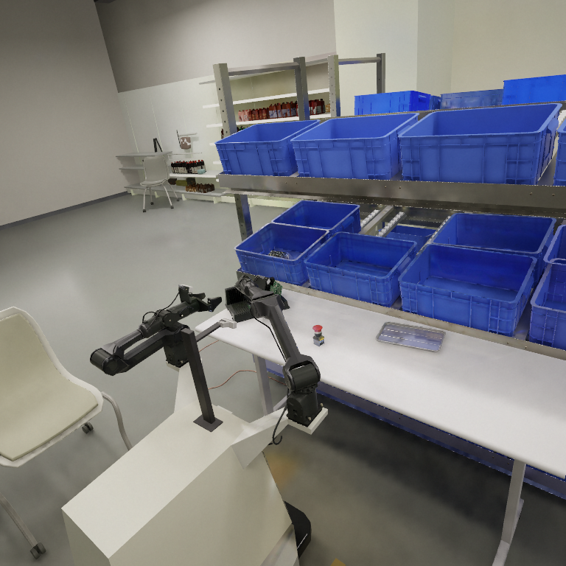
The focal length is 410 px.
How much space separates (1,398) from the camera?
1910mm

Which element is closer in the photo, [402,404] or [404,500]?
[402,404]

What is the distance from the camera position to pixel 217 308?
359.5cm

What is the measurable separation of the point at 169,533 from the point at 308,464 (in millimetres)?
994

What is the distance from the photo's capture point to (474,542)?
156.9 centimetres

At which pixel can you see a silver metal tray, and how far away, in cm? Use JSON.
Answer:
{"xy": [413, 333], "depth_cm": 158.7}

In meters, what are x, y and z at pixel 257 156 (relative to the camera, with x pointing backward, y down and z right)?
(-1.830, -0.565, -0.114)

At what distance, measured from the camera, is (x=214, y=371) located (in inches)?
108.58

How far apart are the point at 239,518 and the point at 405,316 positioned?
968mm

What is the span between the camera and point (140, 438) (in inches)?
89.72

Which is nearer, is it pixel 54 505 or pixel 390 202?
pixel 390 202

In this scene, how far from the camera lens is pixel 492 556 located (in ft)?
4.983

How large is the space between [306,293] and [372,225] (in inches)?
26.89

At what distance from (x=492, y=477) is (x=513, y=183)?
131.2 centimetres

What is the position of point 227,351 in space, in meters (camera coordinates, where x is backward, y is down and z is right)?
(-2.966, 0.494, -0.403)

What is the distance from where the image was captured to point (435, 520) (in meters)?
1.664

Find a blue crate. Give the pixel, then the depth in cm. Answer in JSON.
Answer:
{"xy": [323, 151], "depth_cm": 160.2}

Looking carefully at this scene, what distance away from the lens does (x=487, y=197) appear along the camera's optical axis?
1298 mm

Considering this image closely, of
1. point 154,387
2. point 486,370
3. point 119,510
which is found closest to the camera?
point 119,510
